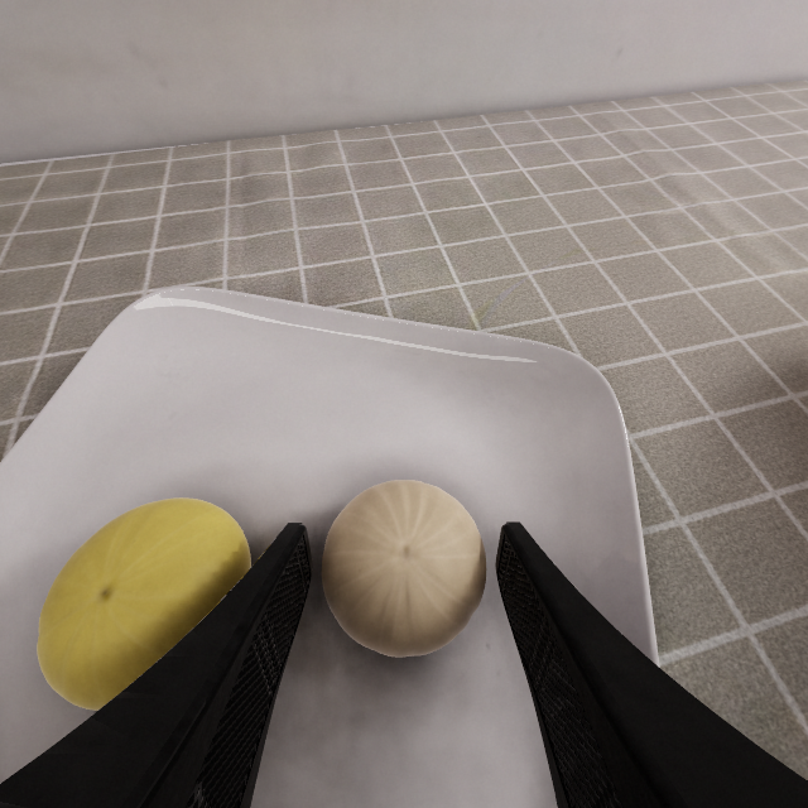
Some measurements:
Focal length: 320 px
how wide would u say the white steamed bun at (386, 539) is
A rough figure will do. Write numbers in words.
five centimetres
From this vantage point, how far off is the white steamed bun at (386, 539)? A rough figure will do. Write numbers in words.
nine centimetres
